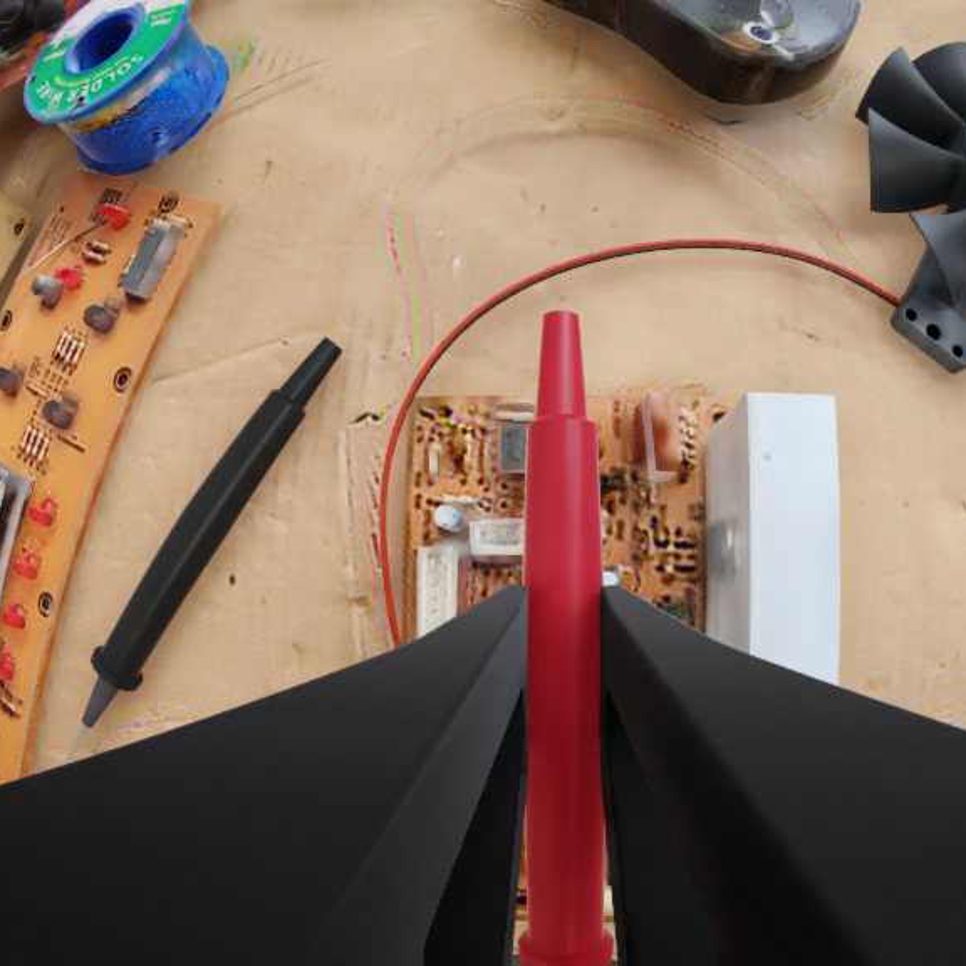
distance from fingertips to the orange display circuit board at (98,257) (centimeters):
16
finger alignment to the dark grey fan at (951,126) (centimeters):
right by 10 and up by 9
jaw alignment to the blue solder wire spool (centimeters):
left by 11 and up by 11
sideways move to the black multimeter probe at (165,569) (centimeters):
left by 9
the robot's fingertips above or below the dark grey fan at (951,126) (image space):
below
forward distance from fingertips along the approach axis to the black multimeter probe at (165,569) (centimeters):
4
